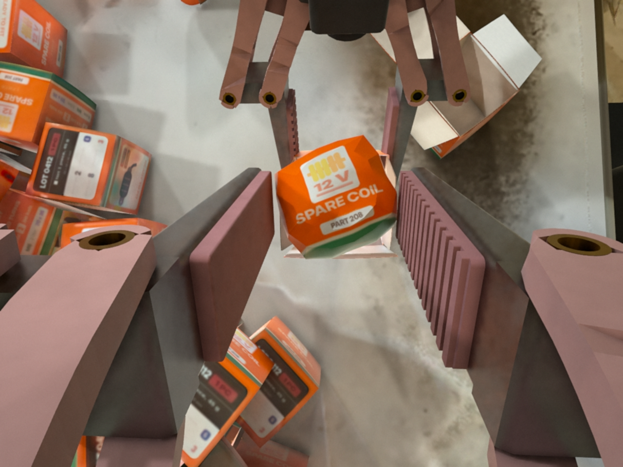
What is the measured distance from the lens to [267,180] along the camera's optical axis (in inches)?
3.93

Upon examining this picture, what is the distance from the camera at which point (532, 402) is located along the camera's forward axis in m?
0.044

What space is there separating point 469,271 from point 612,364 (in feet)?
0.093

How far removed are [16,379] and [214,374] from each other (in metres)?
0.166

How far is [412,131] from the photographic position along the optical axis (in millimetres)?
236

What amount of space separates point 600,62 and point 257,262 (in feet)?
1.071

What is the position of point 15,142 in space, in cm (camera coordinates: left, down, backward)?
(20.0, -6.1, -25.6)

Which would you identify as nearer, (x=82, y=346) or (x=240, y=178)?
(x=82, y=346)

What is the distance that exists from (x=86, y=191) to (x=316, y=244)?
203 mm

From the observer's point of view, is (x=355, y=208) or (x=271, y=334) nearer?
(x=355, y=208)

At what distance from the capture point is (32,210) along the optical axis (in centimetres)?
24.1

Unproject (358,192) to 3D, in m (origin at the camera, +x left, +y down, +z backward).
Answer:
(-0.012, -0.011, -0.099)

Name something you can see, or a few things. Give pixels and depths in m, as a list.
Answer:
- orange package (337, 176): 0.099 m
- closed orange box (304, 369): 0.227 m

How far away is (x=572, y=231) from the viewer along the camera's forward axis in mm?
45

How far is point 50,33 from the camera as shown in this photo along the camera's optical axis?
28.6 cm

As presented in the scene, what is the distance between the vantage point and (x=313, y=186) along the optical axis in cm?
10.0

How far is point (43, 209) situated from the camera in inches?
9.47

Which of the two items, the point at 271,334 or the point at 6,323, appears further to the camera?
the point at 271,334
